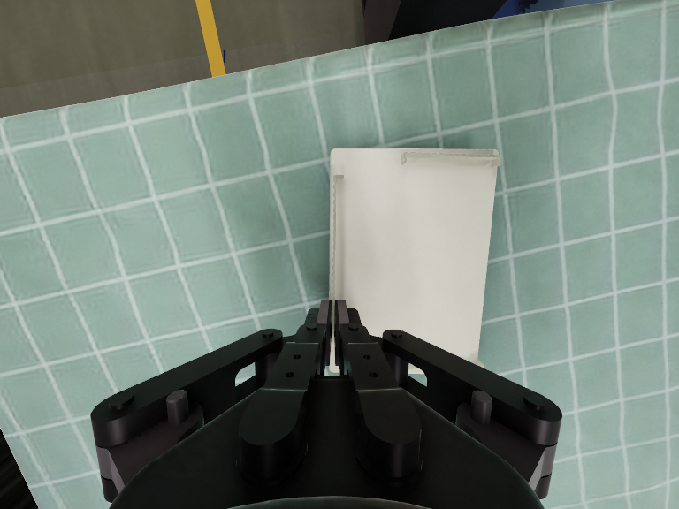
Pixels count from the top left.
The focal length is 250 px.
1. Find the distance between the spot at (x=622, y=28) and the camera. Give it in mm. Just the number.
160
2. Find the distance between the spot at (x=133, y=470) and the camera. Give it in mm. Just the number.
56
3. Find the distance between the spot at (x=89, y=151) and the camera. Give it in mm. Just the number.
158
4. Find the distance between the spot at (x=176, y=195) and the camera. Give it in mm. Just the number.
165
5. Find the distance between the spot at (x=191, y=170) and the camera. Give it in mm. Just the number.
163
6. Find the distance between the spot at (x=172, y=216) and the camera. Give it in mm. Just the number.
167
